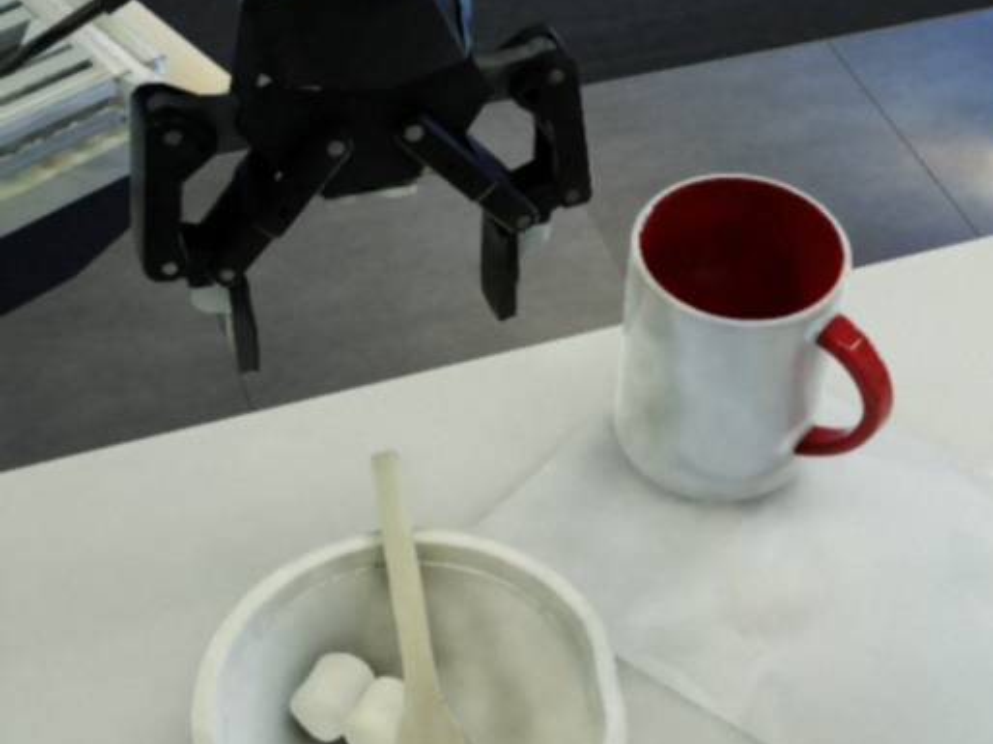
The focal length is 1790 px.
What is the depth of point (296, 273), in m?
2.075
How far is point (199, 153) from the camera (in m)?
0.553
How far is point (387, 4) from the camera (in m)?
0.524
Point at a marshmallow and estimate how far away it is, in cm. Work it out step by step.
Pixel: (373, 712)
Endpoints: (350, 713), (397, 725)
Size in pixels = √((397 - 350)² + (725 - 713)²) = 49 px
Actual size ≈ 1.9 cm
Depth = focal length × actual size / size in pixels = 1790 × 1.9 / 49 = 69.4 cm
